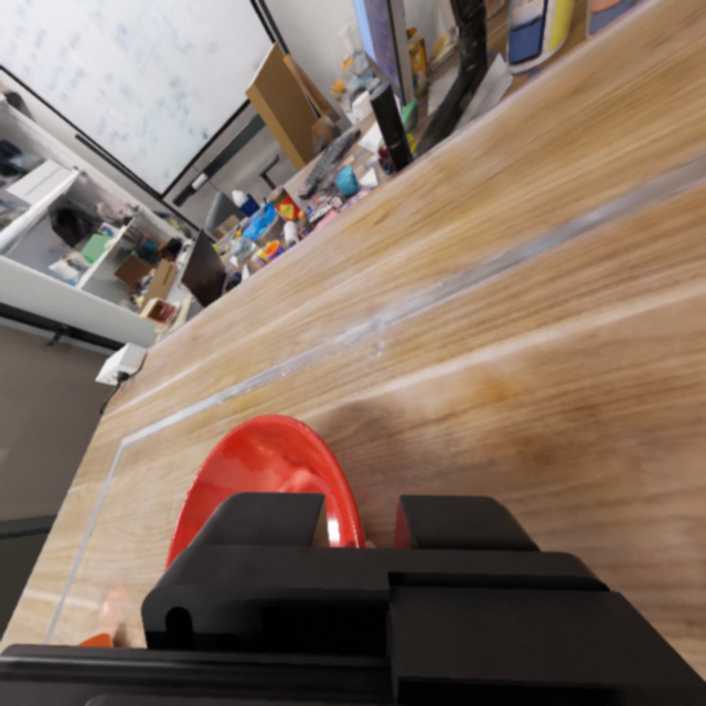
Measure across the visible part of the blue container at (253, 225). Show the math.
Real size: about 14.0 cm
Endpoints: (242, 235), (274, 208)
Apparent size = sqrt((274 - 242)^2 + (235 - 208)^2) = 42 px
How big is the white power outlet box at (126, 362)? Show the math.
Real size: about 15.6 cm
Endpoints: (101, 382), (145, 348)
Apparent size = sqrt((145 - 101)^2 + (382 - 348)^2) = 56 px
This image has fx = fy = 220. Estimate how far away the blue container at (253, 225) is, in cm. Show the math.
Depth = focal length * real size / apparent size = 220 * 14.0 / 42 = 73.3 cm
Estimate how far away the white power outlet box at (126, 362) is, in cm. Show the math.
Depth = focal length * real size / apparent size = 220 * 15.6 / 56 = 61.3 cm
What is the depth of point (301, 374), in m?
0.29
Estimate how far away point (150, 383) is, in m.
0.54
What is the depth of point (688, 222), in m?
0.16
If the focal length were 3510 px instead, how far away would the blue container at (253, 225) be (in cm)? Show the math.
Depth = focal length * real size / apparent size = 3510 * 14.0 / 42 = 1170.0 cm
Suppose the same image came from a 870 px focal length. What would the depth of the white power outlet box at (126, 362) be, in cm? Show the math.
Depth = focal length * real size / apparent size = 870 * 15.6 / 56 = 242.4 cm
